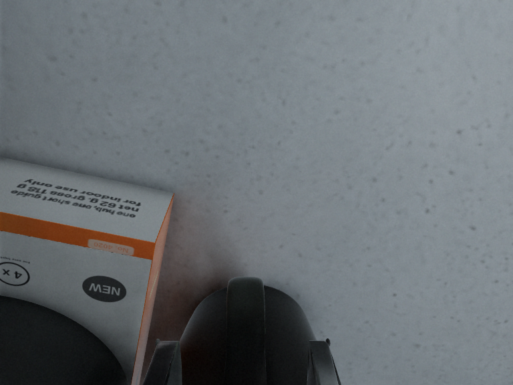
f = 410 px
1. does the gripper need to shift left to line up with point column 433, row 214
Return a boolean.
False
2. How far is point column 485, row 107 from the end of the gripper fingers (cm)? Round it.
The gap is 15 cm.
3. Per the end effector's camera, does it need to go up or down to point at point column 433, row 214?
Head up to aim at point column 433, row 214.
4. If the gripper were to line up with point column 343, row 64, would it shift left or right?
I'm going with right.
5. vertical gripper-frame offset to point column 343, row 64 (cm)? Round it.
10 cm up in the tool frame.
